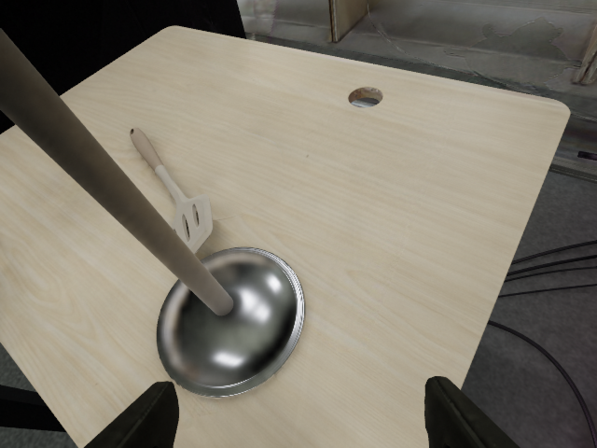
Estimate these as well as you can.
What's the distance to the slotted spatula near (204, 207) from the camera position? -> 0.349 m
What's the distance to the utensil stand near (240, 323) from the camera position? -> 0.295 m
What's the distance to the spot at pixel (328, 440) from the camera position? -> 0.250 m
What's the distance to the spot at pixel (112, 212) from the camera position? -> 0.175 m
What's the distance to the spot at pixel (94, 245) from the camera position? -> 0.401 m
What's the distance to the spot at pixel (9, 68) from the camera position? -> 0.116 m
